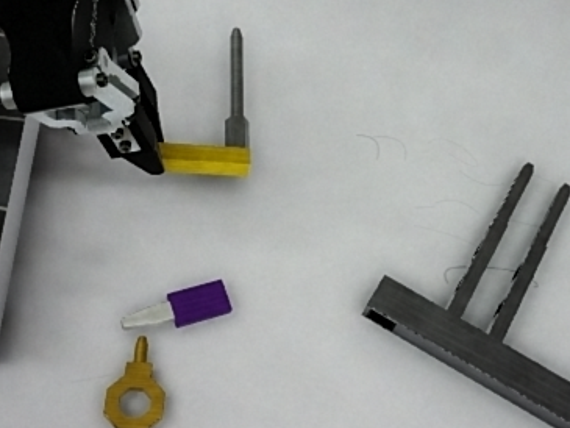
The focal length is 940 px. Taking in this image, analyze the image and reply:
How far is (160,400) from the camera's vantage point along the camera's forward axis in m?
0.437

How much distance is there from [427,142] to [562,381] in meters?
0.155

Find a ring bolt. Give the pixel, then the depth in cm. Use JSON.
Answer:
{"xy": [138, 372], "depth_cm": 44.2}

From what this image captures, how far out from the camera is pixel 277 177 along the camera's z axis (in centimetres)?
50.9

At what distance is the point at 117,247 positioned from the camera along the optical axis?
0.477 metres

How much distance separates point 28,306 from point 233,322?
0.096m

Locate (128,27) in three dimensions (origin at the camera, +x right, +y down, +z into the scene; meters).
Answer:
(-0.066, -0.079, 0.408)

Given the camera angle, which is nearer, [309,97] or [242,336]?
[242,336]

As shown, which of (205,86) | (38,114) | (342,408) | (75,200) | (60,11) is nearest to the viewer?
(60,11)

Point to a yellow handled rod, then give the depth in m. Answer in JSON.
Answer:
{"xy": [216, 155], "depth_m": 0.469}

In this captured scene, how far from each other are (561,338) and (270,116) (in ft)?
0.650

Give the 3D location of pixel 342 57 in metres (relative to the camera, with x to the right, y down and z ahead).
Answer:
(0.034, -0.092, 0.554)

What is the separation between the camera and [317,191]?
1.668 feet

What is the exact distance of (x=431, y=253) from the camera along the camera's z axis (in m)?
0.500

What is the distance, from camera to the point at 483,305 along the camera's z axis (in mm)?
490

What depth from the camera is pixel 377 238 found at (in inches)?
19.68

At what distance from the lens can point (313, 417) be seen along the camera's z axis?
449mm

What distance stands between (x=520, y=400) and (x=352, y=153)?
0.162 meters

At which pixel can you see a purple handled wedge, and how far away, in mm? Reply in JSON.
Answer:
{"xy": [213, 305], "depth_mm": 464}

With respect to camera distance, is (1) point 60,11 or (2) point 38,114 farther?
(2) point 38,114
